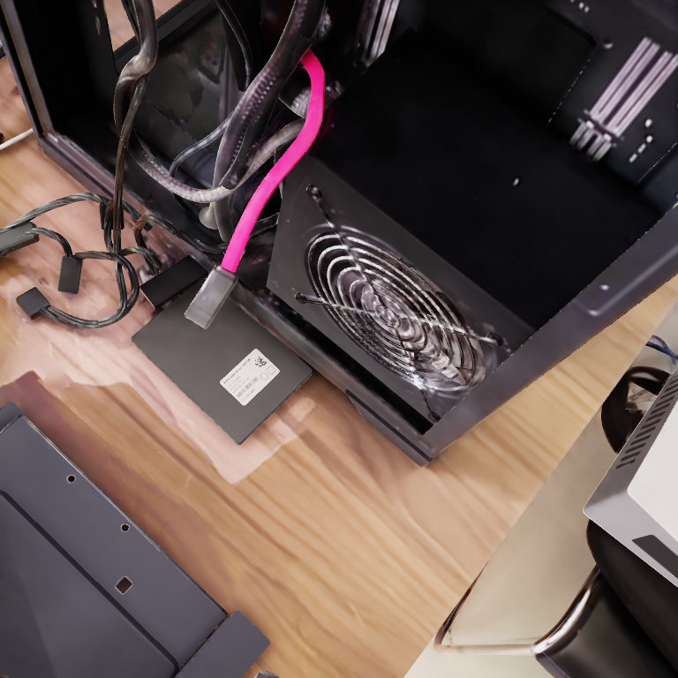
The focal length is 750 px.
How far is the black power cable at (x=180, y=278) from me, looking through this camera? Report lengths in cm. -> 48.8
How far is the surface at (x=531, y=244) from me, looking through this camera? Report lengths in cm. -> 31.3
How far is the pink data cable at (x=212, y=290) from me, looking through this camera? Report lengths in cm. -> 32.0
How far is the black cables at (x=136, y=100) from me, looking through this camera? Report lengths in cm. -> 36.0
